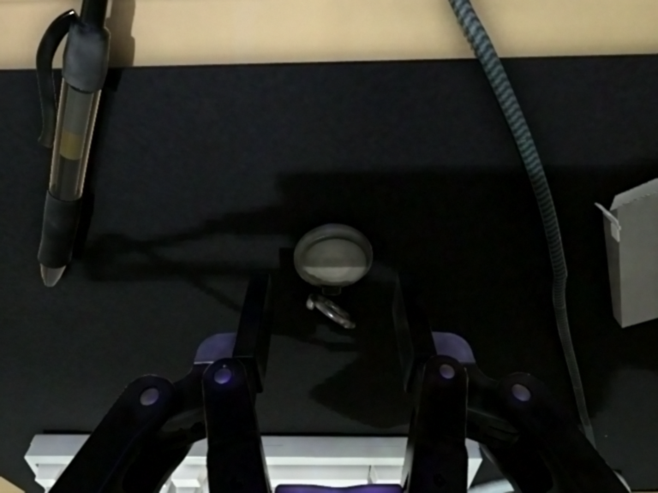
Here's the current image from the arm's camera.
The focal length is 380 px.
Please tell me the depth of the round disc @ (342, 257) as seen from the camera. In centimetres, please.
15.5 cm
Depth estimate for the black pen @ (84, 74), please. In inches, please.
4.2 in
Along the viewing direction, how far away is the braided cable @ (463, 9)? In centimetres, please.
10.7 cm
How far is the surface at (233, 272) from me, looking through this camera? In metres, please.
0.174 m
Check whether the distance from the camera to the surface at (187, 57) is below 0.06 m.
No
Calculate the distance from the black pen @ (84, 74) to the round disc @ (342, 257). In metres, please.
0.103 m
